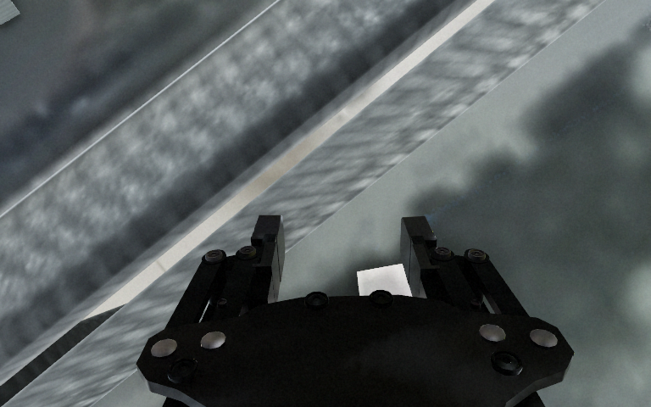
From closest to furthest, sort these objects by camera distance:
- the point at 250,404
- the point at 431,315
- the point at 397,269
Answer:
the point at 250,404, the point at 431,315, the point at 397,269

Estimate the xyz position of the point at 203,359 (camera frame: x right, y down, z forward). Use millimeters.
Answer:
(-25, 32, 93)

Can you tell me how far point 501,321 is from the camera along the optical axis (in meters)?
0.10

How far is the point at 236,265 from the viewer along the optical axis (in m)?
0.13

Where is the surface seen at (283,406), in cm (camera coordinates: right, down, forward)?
(-0.8, 3.7, 8.2)

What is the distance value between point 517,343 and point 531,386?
11mm

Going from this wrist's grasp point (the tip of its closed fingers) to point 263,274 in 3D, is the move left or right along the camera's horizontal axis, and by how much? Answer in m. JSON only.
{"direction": "left", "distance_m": 0.024}

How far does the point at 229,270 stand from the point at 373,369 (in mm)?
60

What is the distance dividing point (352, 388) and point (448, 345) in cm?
2.3

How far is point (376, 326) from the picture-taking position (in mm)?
100

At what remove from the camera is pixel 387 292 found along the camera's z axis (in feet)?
0.36

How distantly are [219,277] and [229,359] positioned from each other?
0.139ft

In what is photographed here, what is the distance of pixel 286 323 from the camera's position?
0.335 feet

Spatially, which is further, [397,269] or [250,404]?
[397,269]

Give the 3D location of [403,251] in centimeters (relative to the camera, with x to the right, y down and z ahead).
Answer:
(2.8, 1.7, 15.8)

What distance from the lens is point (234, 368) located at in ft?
0.30

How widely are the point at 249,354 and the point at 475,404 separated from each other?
0.147ft

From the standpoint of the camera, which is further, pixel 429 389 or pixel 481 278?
pixel 481 278

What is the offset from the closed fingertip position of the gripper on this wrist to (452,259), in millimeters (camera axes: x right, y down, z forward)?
(31, 5, -32)

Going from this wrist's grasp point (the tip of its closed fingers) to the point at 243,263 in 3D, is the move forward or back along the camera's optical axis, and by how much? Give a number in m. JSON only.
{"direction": "back", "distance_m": 0.034}

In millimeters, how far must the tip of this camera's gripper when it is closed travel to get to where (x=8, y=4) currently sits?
191

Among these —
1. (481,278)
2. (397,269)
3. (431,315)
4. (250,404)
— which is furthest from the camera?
(397,269)

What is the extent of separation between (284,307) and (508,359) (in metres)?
0.05

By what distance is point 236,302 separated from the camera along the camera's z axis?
113mm

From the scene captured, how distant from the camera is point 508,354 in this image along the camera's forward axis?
0.296ft

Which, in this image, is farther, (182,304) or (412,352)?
(182,304)

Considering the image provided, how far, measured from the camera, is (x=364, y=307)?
106 millimetres
